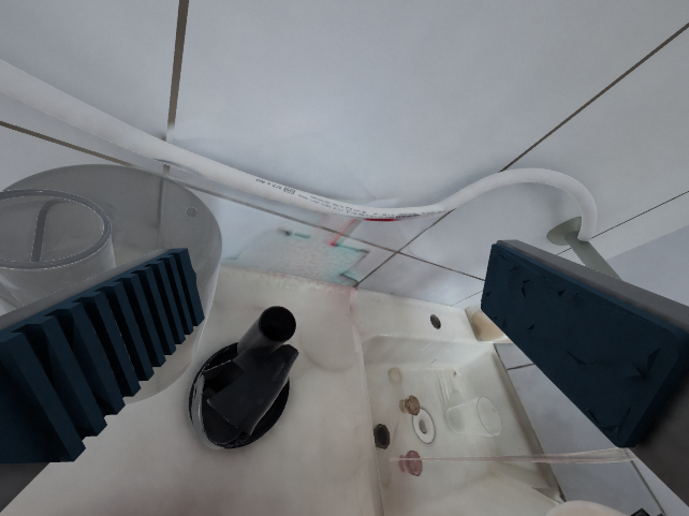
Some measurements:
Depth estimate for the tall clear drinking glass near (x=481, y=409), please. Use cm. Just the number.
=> 56
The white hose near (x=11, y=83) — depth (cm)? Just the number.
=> 11
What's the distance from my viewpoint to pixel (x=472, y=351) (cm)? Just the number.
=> 63
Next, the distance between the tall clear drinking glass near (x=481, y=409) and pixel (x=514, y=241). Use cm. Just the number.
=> 65
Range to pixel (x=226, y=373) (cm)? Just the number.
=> 25
